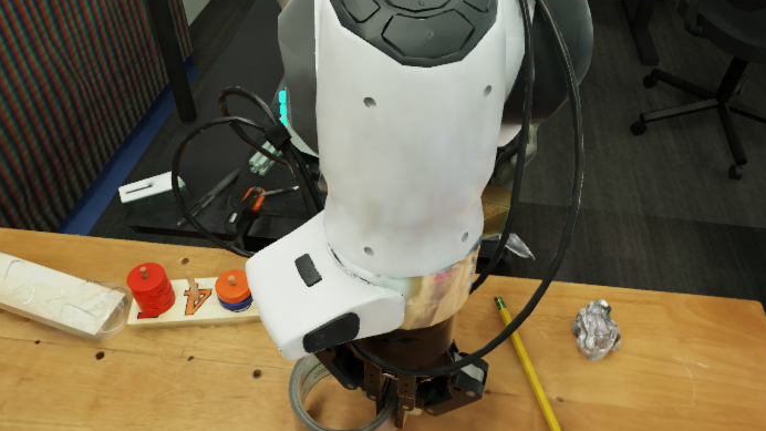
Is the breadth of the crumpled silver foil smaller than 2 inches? yes
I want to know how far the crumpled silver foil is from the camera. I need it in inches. around 22.7 inches
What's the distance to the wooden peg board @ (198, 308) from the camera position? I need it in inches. around 23.5 inches
